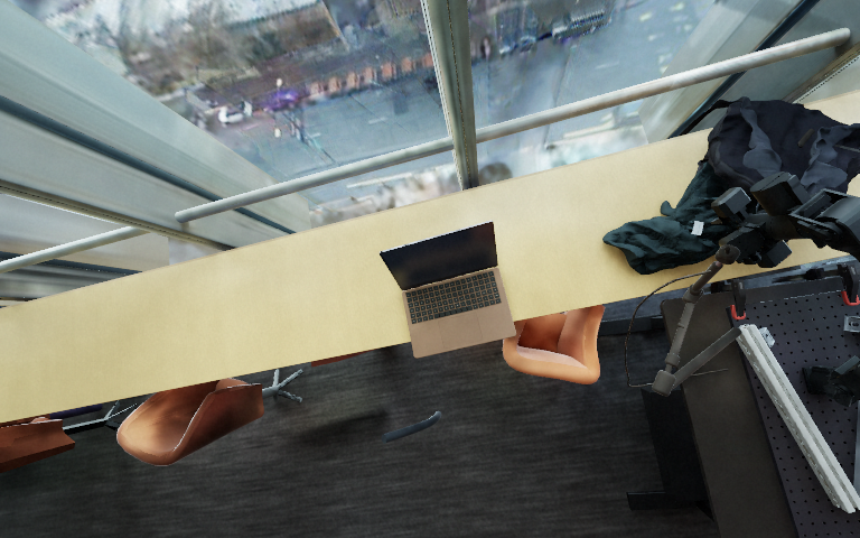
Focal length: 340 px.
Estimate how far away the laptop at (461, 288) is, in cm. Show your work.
True size ~ 32.3 cm
Opposite edges: (404, 305), (501, 278)
Size in the image = sqrt((501 - 404)**2 + (305 - 278)**2) = 101 px
Depth = focal length * true size / size in the image = 340 * 32.3 / 101 = 108.7 cm
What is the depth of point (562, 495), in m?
1.613
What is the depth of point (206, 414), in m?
1.226
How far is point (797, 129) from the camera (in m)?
0.916
